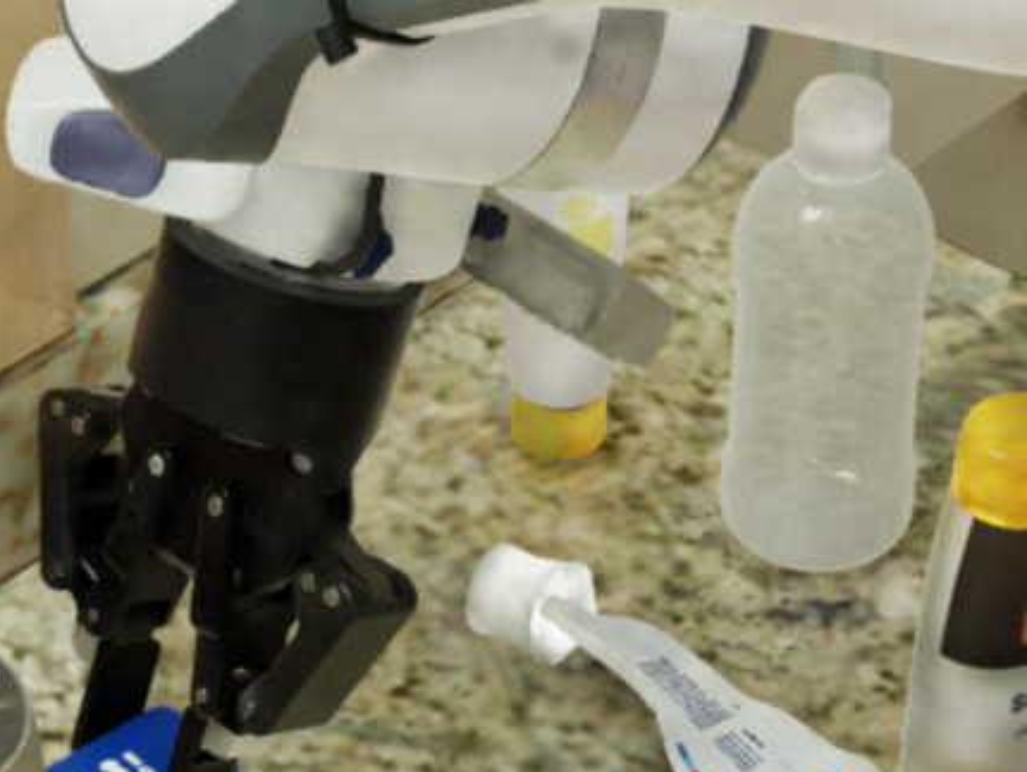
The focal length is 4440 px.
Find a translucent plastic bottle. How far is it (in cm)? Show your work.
Location: (849, 457)
Endpoints: (733, 357), (919, 367)
Apparent size = √((919 - 733)² + (367 - 357)²) = 186 px
Physical size ≈ 5.6 cm
Distance from the camera = focal length × physical size / apparent size = 4440 × 5.6 / 186 = 133.7 cm
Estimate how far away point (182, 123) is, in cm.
105.8
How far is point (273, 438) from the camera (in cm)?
121.6
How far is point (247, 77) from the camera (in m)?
1.036
